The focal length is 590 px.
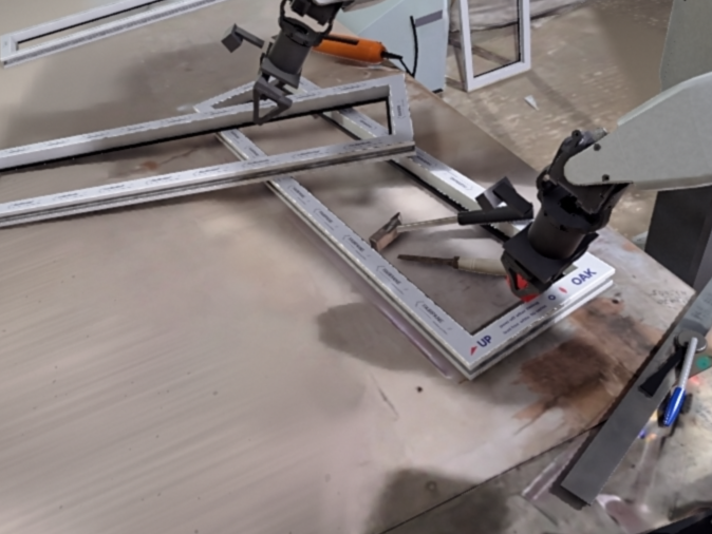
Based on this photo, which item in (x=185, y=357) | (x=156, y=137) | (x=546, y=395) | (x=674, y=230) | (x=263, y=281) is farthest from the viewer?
(x=156, y=137)

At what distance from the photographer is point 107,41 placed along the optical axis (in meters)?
1.915

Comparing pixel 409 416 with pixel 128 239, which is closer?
pixel 409 416

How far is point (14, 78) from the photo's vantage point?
1.795 m

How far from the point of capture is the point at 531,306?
778mm

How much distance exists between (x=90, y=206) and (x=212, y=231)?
0.898 ft

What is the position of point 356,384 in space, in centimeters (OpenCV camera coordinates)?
(0.1, 15.4, 76.8)

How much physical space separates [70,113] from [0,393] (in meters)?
0.935

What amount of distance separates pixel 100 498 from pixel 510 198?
0.609 meters

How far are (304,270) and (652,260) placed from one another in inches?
20.50

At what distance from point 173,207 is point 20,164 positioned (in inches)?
18.44

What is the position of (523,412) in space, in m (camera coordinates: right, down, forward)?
(0.200, 0.174, 0.702)

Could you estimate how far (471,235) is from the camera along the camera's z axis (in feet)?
3.108

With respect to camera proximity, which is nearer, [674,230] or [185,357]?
[185,357]

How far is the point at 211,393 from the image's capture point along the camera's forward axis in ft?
2.605

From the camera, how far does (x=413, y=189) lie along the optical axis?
3.490 feet

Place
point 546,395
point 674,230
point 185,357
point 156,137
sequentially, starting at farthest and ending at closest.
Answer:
point 156,137 → point 674,230 → point 185,357 → point 546,395

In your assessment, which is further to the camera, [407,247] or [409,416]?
[407,247]

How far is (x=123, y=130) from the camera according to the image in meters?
1.297

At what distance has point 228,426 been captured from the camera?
2.461 ft

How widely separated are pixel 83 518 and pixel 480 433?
18.69 inches

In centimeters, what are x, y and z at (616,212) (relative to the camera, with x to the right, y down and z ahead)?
(91.0, -19.0, 205.1)

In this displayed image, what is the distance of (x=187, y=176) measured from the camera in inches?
43.54
